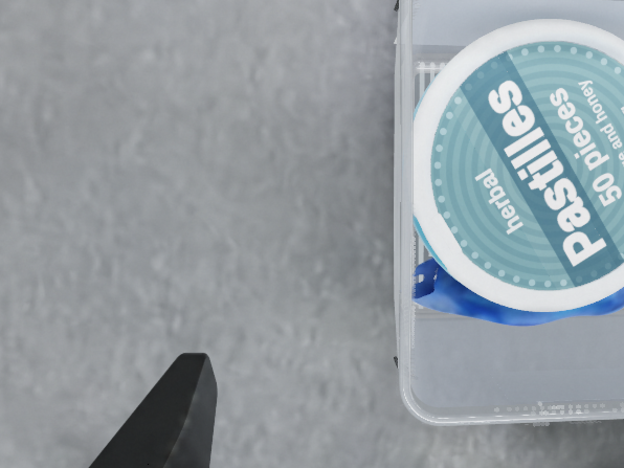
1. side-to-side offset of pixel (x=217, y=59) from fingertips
Left: 2.2 inches.
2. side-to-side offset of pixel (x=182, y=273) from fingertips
Left: 2.7 inches.
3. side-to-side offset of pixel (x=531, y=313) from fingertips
Right: 1.5 inches.
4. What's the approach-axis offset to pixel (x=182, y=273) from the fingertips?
3.3 inches.
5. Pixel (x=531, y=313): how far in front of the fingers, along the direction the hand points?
2.7 inches.
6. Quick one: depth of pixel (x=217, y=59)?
8.1 inches.
